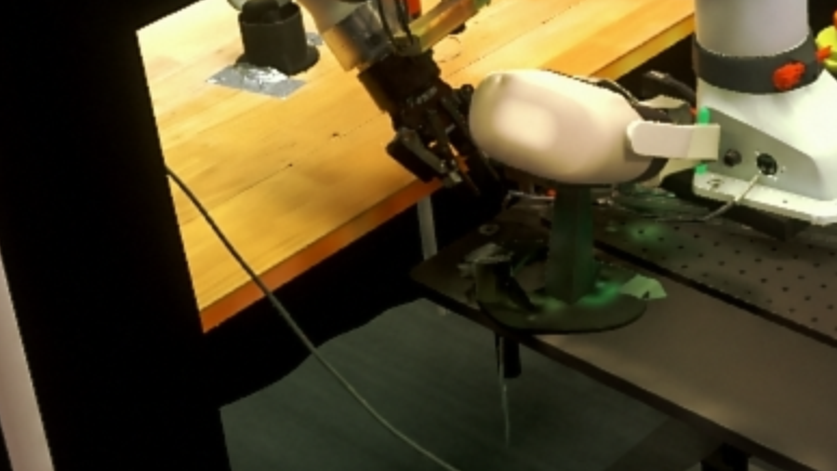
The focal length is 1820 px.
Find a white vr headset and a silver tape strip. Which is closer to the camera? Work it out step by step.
White vr headset: at (533, 128), depth ≈ 166.8 cm
Silver tape strip: at (262, 76), depth ≈ 223.0 cm
Comparison: 166.8 < 223.0
Closer to the camera: white vr headset
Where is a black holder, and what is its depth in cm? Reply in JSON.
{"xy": [286, 50], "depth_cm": 223.3}
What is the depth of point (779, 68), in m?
1.757
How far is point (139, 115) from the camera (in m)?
1.346
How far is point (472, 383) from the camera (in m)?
3.081
